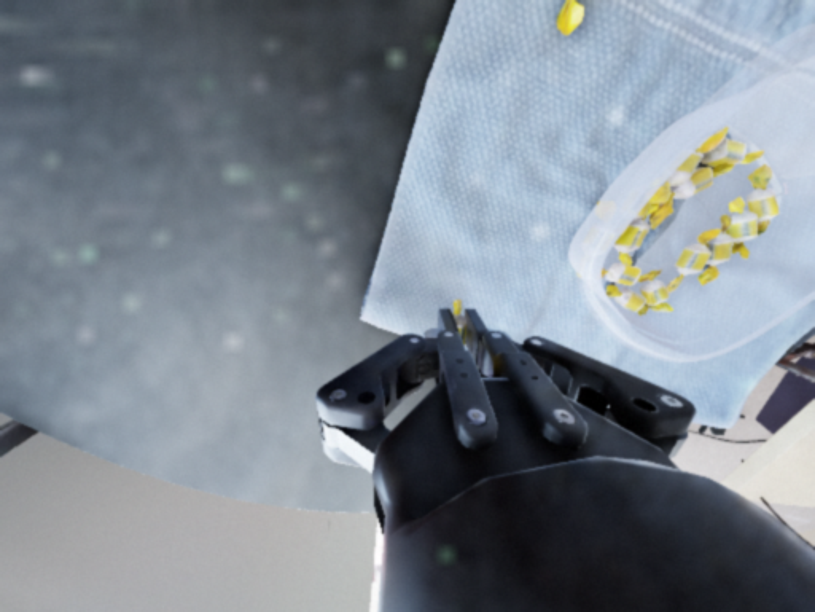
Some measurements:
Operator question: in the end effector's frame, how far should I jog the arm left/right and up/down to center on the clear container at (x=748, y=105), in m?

Right 0.178m and up 0.132m

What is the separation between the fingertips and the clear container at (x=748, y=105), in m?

Approximately 0.224m

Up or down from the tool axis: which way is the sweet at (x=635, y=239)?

Up

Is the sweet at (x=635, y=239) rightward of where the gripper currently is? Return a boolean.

True

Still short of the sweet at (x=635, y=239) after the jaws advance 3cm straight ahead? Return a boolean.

True

